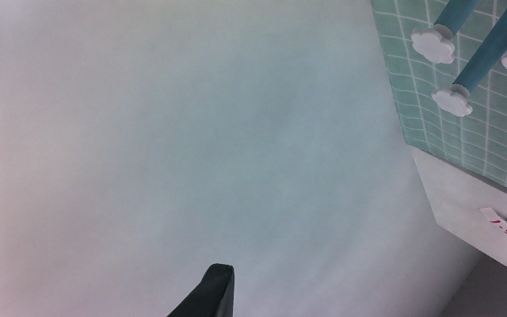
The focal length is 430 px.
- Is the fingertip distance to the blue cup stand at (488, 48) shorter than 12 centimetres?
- No
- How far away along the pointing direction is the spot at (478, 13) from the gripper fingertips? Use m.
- Approximately 0.381 metres
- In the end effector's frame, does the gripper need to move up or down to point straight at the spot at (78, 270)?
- Down
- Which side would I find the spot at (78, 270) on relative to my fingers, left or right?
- Left
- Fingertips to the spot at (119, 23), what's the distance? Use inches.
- Approximately 11.7 inches
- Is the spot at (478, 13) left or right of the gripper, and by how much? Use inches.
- 6.3 inches right
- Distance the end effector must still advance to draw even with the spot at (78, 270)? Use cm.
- Approximately 27.1 centimetres
